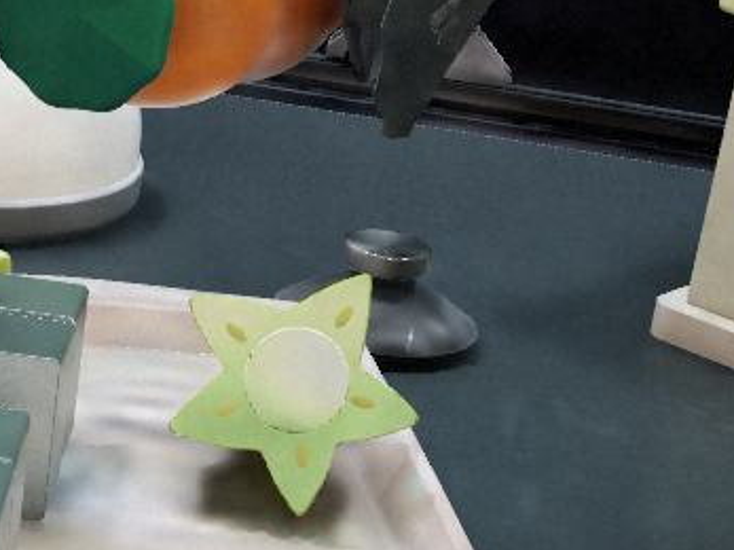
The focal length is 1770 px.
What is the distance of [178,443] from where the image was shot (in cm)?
41.2

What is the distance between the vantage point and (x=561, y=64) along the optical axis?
755mm

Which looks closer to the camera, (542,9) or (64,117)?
(64,117)

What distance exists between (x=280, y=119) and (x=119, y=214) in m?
0.168

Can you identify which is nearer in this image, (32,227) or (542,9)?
(32,227)

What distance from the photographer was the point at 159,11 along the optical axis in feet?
0.634

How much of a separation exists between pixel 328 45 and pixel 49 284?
1.181 feet

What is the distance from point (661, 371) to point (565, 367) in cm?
2.9

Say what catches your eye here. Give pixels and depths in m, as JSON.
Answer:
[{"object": "green toy", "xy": [290, 383], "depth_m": 0.375}]

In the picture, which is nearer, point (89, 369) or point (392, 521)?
point (392, 521)

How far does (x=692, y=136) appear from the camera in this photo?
0.735 m

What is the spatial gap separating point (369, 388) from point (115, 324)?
0.106m

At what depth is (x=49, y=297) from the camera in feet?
1.263

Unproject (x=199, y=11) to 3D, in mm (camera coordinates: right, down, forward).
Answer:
(-20, -31, 206)

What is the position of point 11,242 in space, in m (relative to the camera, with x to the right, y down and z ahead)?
(-0.106, -0.010, 0.524)

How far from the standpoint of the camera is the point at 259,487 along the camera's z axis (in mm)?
397

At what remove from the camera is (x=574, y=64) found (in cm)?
75.4

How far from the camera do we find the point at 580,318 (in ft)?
1.784
